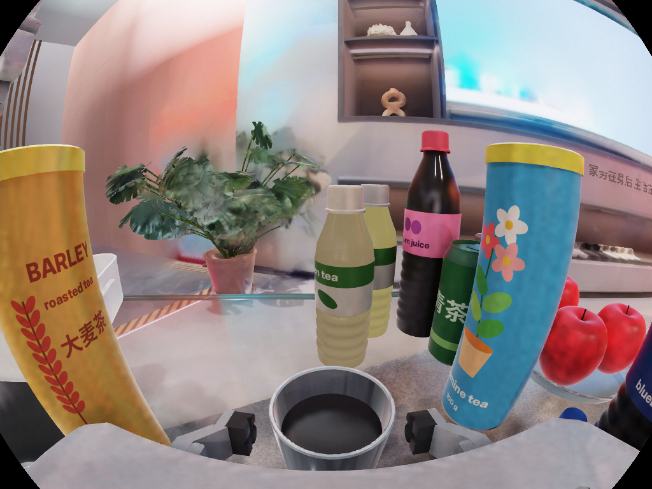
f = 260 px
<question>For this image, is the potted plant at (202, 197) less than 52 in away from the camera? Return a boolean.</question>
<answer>true</answer>
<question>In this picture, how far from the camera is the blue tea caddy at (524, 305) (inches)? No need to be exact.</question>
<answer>4 in</answer>
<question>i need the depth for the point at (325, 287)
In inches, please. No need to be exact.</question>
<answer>8 in</answer>
